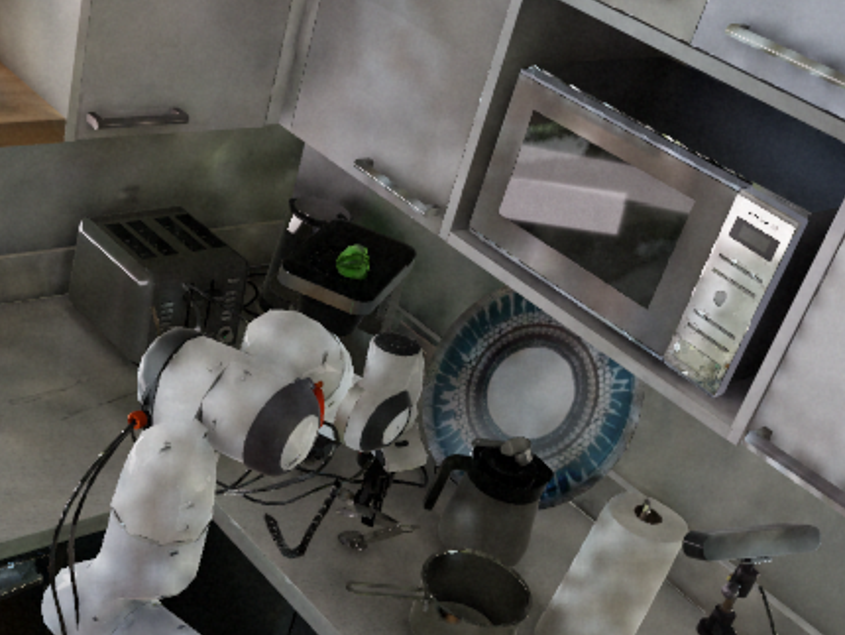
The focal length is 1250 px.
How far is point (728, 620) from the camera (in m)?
1.38
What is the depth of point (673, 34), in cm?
157.0
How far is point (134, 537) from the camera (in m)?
1.35
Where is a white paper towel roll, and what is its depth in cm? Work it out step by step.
Location: (600, 622)
Edges: (571, 562), (648, 607)
Size in pixels = √((648 − 571)² + (607 − 562)²) = 89 px
Actual size ≈ 12.6 cm
Depth = focal length × actual size / size in pixels = 1250 × 12.6 / 89 = 177.0 cm
